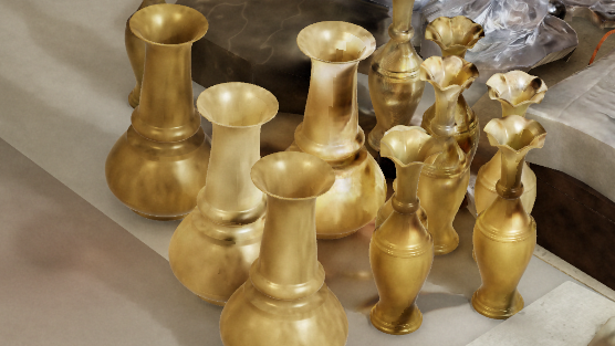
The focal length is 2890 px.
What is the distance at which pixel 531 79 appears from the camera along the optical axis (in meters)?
4.36

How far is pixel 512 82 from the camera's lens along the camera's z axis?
4362mm

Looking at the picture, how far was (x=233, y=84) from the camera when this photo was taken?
4282 millimetres

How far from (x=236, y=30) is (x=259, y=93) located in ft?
1.87

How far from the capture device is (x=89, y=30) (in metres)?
5.00

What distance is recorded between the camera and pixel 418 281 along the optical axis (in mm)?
4282

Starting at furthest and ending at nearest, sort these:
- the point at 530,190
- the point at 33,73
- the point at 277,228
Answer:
the point at 33,73
the point at 530,190
the point at 277,228

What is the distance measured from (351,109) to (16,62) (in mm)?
739

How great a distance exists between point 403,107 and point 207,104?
1.709 feet

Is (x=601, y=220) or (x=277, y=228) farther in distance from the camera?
(x=601, y=220)

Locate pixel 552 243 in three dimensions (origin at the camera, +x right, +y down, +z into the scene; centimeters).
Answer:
(38.2, 11.0, 451.0)

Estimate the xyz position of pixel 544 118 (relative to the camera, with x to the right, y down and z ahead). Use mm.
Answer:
(360, -82, 4384)

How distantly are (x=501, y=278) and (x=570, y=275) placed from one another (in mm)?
185

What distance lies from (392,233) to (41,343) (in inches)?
21.40

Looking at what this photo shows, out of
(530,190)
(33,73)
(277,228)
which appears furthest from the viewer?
(33,73)

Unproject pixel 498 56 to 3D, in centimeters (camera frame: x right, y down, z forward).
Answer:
(32.2, -19.6, 488.3)

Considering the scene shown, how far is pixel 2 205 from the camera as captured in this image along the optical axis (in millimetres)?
4560

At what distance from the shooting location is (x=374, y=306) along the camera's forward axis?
4368 millimetres

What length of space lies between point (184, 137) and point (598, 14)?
3.099 feet

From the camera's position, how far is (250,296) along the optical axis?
418.8 cm

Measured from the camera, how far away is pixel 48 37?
4.97 m

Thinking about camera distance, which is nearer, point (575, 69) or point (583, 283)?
point (583, 283)

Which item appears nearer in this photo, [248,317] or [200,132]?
[248,317]
